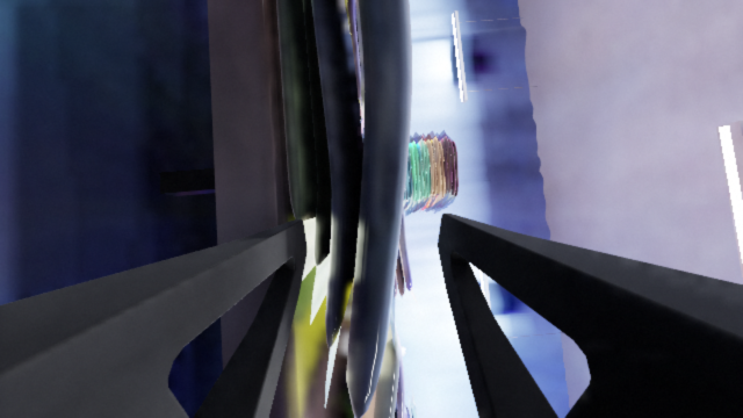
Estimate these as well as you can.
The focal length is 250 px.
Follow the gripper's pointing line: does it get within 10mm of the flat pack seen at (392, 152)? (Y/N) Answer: N
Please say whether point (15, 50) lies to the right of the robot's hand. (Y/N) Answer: N
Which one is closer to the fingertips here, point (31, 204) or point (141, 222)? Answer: Go with point (31, 204).
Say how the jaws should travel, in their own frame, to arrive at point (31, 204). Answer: Shift 313mm left, 55mm down and 129mm forward.
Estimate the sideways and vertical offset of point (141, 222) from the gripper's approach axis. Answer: Move 313mm left and 126mm down.
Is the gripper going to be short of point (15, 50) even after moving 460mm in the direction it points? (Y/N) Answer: N
